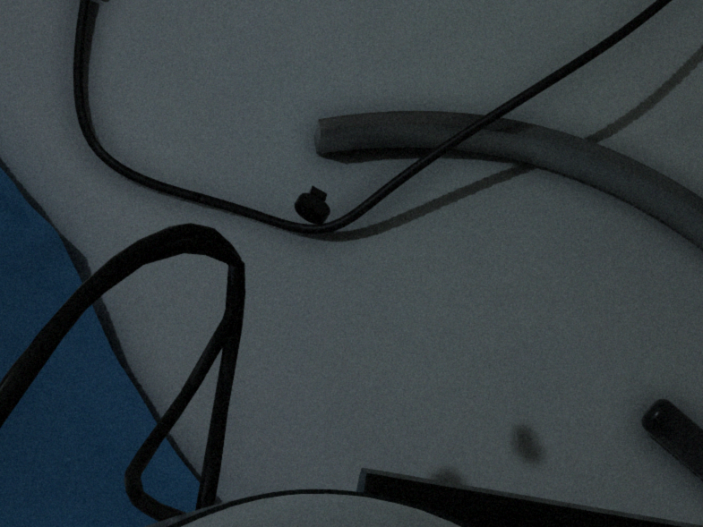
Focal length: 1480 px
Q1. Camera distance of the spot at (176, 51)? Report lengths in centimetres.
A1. 58.1 cm

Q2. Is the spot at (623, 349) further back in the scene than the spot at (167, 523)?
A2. yes

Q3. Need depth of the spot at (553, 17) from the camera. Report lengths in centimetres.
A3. 60.7 cm

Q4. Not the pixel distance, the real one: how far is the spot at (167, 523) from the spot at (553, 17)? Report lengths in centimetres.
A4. 41.2 cm

